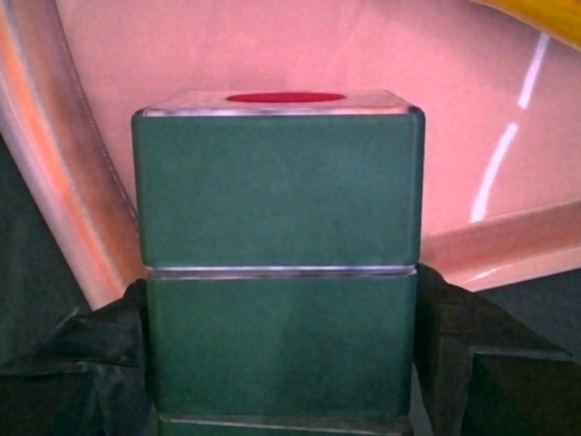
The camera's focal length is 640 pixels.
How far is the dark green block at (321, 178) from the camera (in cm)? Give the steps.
Physical size: about 3.7 cm
Endpoints: (134, 180), (423, 178)
Size in the image = sqrt((423 - 134)^2 + (180 - 178)^2) = 289 px
Depth = focal length * physical size / size in the image = 640 * 3.7 / 289 = 8.2 cm
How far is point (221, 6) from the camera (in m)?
0.151
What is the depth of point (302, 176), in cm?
8.1
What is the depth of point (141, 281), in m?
0.104
